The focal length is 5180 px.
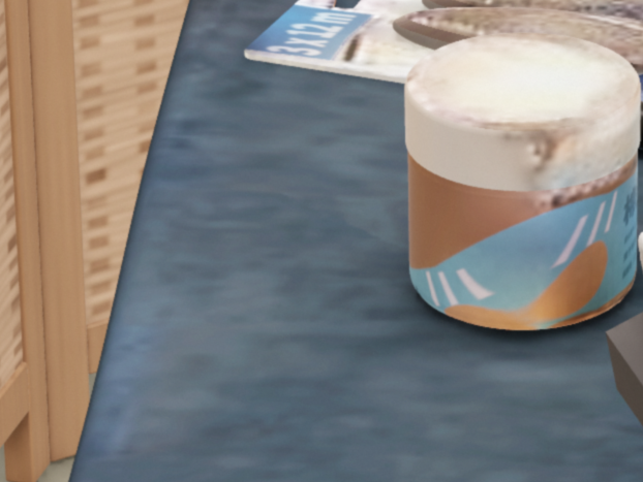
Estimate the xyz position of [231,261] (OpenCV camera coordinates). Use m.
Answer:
(-0.029, 0.007, 1.671)

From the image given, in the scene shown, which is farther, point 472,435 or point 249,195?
point 249,195

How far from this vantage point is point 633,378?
119.5 cm

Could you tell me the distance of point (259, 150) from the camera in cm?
174.4

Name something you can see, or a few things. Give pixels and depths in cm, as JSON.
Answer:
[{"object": "brown jar", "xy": [521, 269], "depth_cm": 161.0}]

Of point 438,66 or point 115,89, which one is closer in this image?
point 438,66

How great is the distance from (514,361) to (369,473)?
0.270 feet

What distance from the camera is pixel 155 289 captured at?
65.13 inches

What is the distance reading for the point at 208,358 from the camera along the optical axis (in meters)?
1.61

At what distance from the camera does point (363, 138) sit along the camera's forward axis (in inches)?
68.90

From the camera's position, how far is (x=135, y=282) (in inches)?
65.31

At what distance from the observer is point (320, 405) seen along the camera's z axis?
158.4 cm

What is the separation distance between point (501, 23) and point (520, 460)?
28.6cm

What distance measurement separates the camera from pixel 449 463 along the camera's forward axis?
1.55 meters

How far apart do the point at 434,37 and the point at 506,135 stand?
220 mm

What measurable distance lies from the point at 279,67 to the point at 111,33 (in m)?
1.13

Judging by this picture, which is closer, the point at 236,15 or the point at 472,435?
the point at 472,435

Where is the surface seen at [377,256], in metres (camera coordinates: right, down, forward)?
(0.018, 0.005, 1.672)
